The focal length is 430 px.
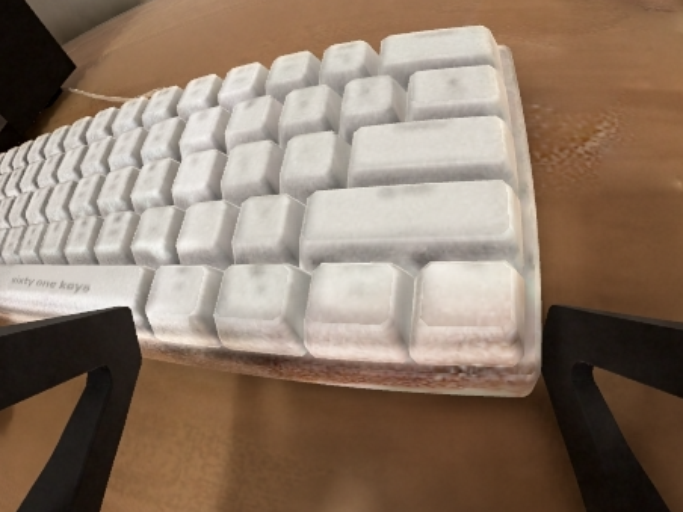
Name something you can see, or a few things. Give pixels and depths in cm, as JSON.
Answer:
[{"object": "white keyboard", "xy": [426, 254], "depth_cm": 9.1}]

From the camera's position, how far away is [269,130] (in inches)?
4.88

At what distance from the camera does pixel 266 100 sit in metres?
0.127

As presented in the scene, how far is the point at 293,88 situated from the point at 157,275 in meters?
0.071

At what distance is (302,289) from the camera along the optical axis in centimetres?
9.9

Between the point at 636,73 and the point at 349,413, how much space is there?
6.56 inches

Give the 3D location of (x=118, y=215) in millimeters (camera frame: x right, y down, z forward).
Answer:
(-73, -14, 128)

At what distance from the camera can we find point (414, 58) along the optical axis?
0.115 metres

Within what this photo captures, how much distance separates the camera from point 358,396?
10.5 cm

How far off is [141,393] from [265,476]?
53 millimetres

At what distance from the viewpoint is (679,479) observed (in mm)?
69

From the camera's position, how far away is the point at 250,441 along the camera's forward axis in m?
0.106

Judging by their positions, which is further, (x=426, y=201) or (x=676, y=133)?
(x=676, y=133)

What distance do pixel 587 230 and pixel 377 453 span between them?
0.276 feet

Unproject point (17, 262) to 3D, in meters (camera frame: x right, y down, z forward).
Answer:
(-0.140, 0.002, 0.149)

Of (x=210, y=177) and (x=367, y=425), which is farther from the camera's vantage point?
(x=210, y=177)

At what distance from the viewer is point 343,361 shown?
95 millimetres
